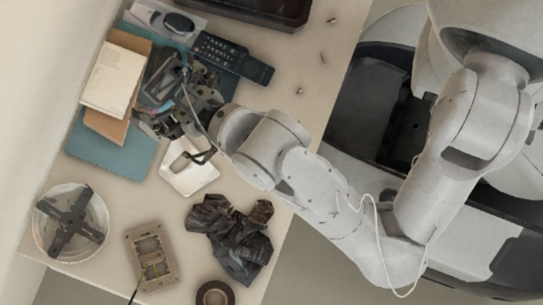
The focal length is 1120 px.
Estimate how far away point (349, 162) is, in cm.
252.6
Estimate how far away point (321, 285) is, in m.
2.815
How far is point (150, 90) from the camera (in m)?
1.605
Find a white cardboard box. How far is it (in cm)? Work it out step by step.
Position in the image: (97, 92)
Opposite edges: (100, 111), (125, 48)
Size in the image = √((125 - 100)² + (111 - 48)²) = 68 px
Real size ≈ 12.5 cm
Distance from the camera = focal length · real size / size in the image = 1120 · 12.5 / 68 = 205.9 cm
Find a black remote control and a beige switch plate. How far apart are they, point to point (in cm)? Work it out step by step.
Black remote control: pixel (259, 69), depth ≈ 210.9 cm
Beige switch plate: pixel (167, 251), depth ≈ 204.2 cm
Difference across the image ≈ 37.6 cm
Depth difference = 210.9 - 204.2 = 6.7 cm
Straight-line distance = √(difference across the image² + depth difference²) = √(37.6² + 6.7²) = 38.2 cm
